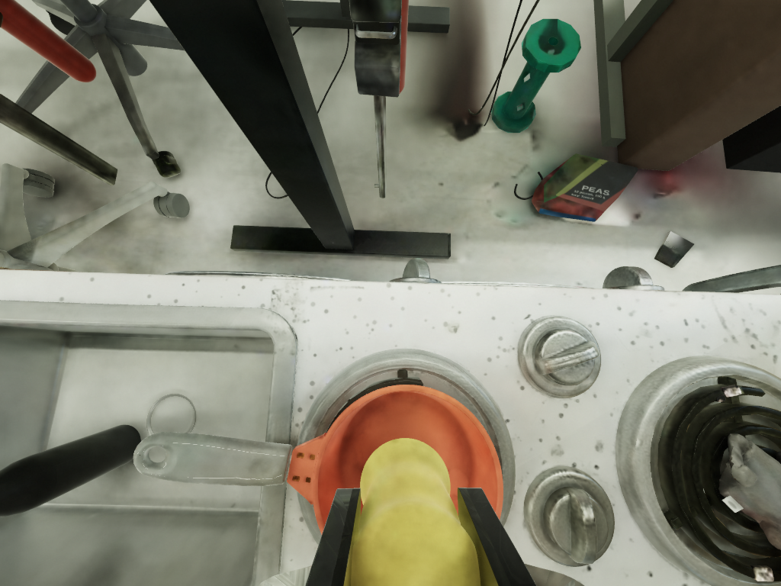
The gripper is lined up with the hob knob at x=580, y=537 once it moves 10.0 cm to the right and 5.7 cm down.
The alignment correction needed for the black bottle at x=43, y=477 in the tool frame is 22.1 cm to the left and 3.3 cm down.
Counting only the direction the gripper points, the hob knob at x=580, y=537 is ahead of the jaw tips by 7.5 cm.
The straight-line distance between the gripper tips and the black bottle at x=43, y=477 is 24.0 cm.
